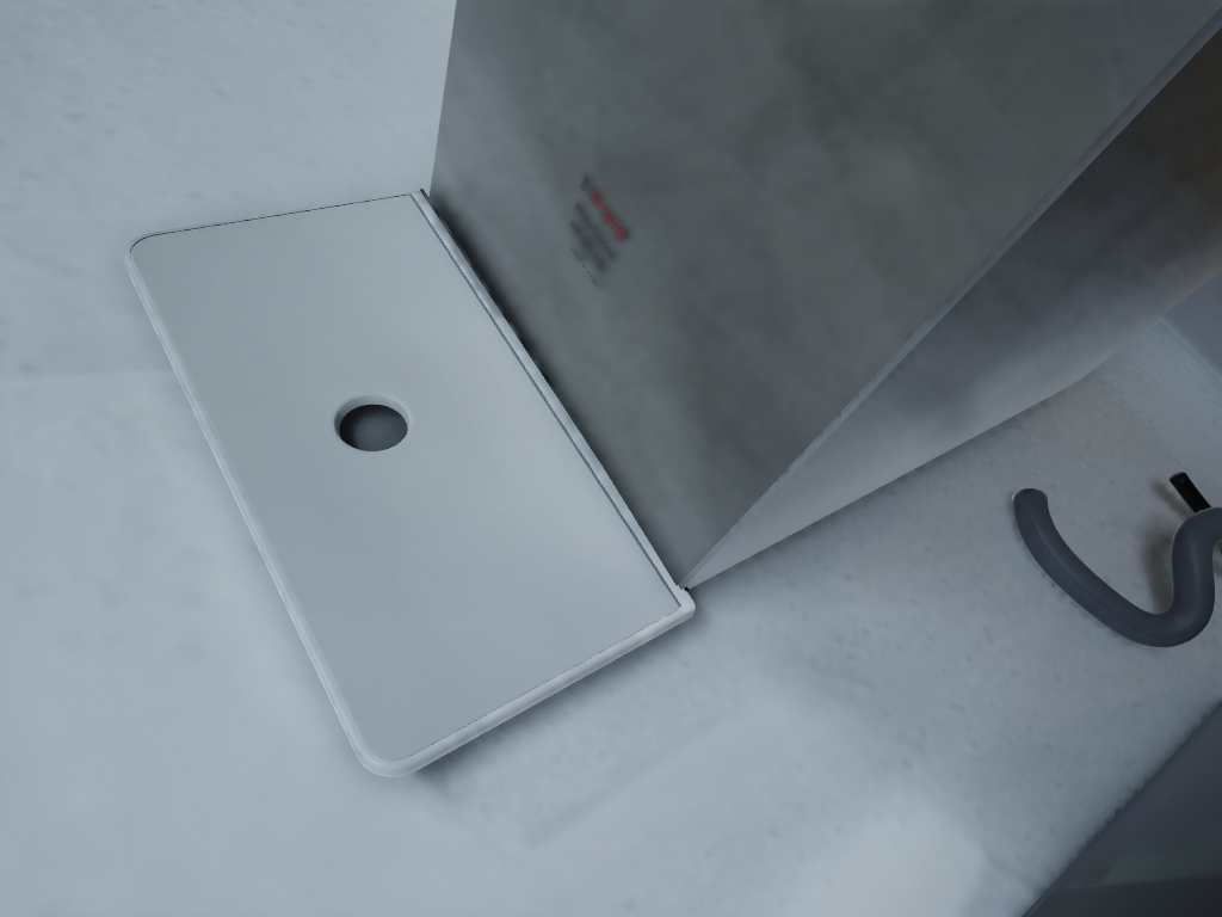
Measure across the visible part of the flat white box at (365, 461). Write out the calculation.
True size: about 10.0 cm
Edge pixels: (244, 519), (546, 376)
Size in pixels = sqrt((546 - 244)^2 + (519 - 376)^2) = 334 px
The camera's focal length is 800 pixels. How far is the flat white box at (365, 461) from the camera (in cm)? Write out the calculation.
Distance from the camera = focal length * true size / size in pixels = 800 * 10.0 / 334 = 24.0 cm
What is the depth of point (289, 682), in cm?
21.2
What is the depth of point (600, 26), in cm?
18.5
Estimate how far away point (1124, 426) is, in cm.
37.8
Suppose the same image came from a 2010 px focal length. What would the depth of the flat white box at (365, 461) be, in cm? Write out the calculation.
Distance from the camera = focal length * true size / size in pixels = 2010 * 10.0 / 334 = 60.2 cm
